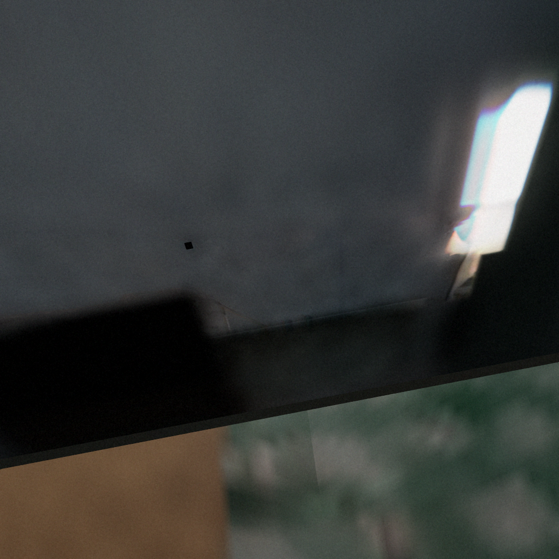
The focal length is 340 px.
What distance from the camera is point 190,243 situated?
1274 mm
